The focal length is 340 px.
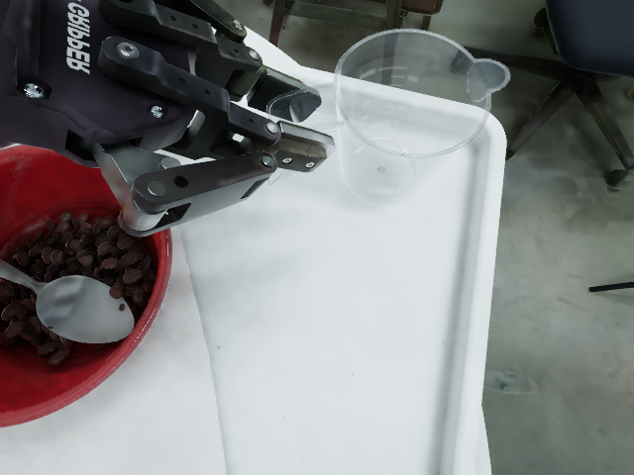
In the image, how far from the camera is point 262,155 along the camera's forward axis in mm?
139

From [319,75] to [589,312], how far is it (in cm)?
112.3

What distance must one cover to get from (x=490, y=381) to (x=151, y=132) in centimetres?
53.5

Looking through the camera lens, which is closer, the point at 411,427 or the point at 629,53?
the point at 411,427

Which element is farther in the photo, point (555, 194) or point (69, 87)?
point (555, 194)

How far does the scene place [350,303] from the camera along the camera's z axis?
0.821ft

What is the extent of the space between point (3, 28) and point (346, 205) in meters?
0.219

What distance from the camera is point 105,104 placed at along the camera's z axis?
107mm

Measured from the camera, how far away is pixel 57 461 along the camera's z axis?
8.21 inches

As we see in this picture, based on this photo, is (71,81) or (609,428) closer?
(71,81)

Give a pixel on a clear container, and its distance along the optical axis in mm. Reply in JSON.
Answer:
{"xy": [379, 87], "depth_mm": 223}

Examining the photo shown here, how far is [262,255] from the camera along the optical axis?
26.0 cm

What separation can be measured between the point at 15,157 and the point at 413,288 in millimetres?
280

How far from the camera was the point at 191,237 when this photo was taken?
263 millimetres

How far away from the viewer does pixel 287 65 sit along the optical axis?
0.286 m

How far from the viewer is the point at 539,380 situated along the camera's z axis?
92.7cm

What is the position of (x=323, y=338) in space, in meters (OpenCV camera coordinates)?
(0.005, 0.072, 0.242)

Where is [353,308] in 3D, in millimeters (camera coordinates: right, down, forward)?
(27, 52, 249)
